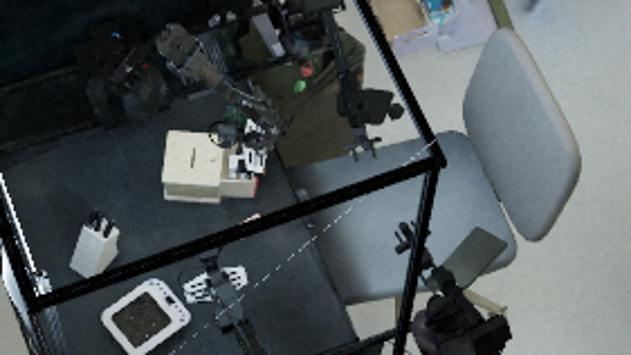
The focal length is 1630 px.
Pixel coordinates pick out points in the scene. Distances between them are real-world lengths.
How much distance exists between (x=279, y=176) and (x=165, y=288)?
0.443 m

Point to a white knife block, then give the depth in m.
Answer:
(99, 257), 4.118 m

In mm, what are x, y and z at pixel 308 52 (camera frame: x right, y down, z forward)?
(-18, -343, 4485)

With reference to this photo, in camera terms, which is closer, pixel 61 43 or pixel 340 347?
pixel 340 347

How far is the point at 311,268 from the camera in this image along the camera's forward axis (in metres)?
4.215

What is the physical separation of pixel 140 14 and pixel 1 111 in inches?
18.05

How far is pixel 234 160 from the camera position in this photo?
4.237 m

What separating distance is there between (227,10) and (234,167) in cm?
55.7

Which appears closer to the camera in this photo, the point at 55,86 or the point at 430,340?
the point at 430,340

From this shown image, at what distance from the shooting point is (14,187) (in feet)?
14.117

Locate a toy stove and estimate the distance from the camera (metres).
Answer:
(142,326), 4.094 metres

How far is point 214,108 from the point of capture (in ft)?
14.524

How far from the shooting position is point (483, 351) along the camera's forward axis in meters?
3.773

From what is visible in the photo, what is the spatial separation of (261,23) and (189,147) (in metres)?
0.646

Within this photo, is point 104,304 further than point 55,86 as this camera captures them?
No

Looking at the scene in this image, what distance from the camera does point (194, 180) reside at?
165.43 inches

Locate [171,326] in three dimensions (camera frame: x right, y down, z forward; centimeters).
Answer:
(-35.9, 37.4, 409.6)

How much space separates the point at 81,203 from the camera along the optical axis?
428.7 centimetres

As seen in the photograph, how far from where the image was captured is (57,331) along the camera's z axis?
9.833 feet
